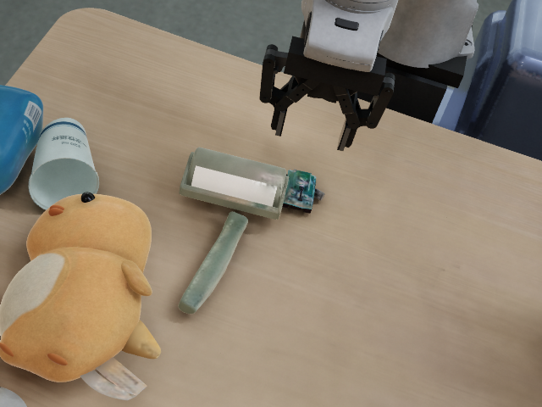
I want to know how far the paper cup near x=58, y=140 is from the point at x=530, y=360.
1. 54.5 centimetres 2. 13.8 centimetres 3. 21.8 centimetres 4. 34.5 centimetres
1
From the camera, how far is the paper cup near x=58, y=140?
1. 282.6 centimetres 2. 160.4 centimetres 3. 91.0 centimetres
3
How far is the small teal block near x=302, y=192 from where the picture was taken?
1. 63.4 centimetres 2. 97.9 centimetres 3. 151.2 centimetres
2
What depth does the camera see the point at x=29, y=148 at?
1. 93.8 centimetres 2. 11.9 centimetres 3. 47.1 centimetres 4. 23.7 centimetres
1
